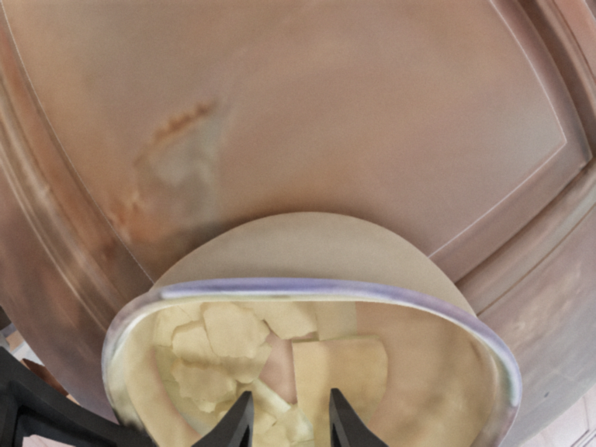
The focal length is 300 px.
fingertip closer (the spot at (360,371) or the spot at (543,59)) ... The spot at (360,371)
lateral correction for the spot at (4,297) ... Left
the spot at (4,297) vertical misalignment, end effector frame ... 1.7 cm up
